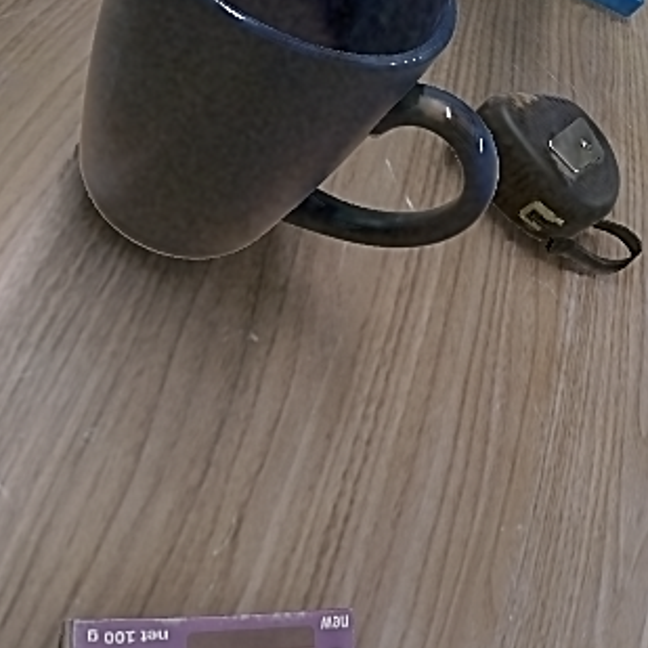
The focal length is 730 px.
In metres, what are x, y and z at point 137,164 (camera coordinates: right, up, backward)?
(-0.048, 0.043, -0.186)

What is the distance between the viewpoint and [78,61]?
0.25 m

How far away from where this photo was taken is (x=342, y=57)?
0.473ft

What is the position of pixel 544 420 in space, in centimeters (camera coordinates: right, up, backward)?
(8.8, -3.6, -28.1)

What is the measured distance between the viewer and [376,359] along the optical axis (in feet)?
0.83

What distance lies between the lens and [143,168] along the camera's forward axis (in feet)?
0.61

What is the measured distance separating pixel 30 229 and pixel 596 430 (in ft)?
0.76

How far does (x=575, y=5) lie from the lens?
430 mm

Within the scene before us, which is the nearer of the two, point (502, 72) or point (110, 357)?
point (110, 357)

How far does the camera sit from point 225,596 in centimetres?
20.0

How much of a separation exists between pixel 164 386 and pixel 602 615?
0.633 feet

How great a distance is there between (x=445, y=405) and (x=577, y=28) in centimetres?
29.0

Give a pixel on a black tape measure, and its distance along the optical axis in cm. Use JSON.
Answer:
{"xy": [550, 198], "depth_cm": 28.6}

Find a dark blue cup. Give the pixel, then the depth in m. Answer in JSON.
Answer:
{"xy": [181, 120], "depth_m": 0.164}

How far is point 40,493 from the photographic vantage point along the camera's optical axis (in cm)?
18.7

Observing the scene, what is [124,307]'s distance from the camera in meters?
0.22

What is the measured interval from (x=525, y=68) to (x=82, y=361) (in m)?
0.28
